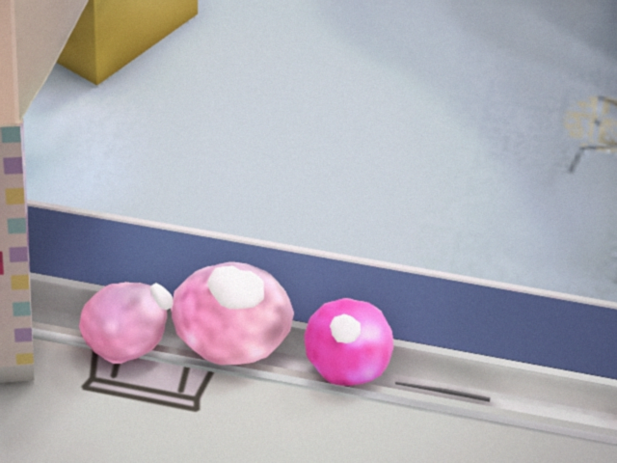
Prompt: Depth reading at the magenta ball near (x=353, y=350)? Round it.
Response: Roughly 52 cm from the viewpoint.

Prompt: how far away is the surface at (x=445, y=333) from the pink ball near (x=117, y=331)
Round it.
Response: It comes to 10 cm.

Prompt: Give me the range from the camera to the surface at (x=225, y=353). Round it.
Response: About 52 cm.

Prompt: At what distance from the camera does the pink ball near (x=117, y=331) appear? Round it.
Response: It's 52 cm away.

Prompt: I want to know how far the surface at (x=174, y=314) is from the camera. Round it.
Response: Its depth is about 53 cm.

